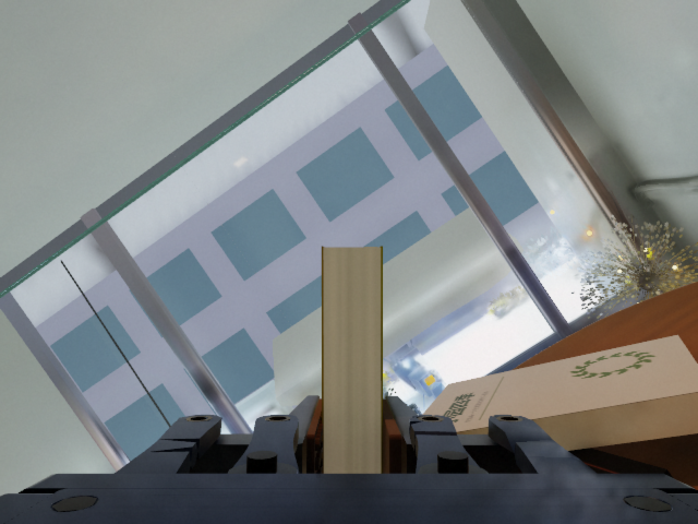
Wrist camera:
Depth-wise, of the yellow book at pixel (353, 409) and the spot at (546, 374), the nearer is the yellow book at pixel (353, 409).
The spot at (275, 449) sits 9 cm from the camera.
Seen from the camera, the spot at (473, 385) lies at a depth of 49 cm.
